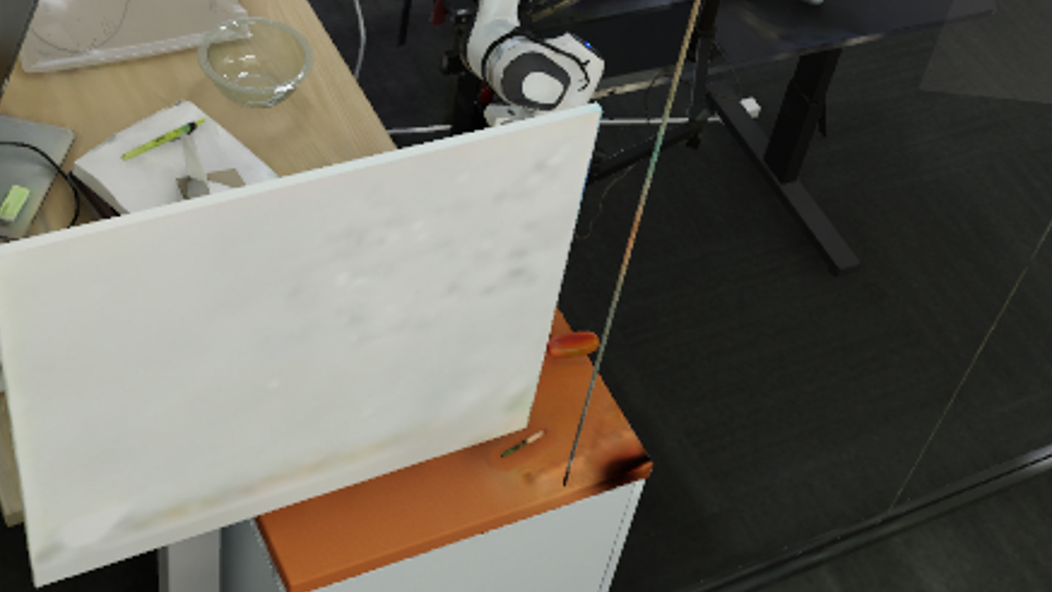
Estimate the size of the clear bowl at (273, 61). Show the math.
Physical span ≈ 17.6 cm
Opposite edges: (197, 62), (312, 62)
Span in the image = 312 − 197 = 115 px
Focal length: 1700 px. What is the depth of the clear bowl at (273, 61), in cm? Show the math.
Distance = focal length × physical span / span in the image = 1700 × 17.6 / 115 = 260.2 cm
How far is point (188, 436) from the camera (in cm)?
211.3
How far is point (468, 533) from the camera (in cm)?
244.8
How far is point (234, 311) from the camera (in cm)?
197.4
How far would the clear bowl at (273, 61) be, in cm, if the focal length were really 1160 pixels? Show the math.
Distance = focal length × physical span / span in the image = 1160 × 17.6 / 115 = 177.5 cm
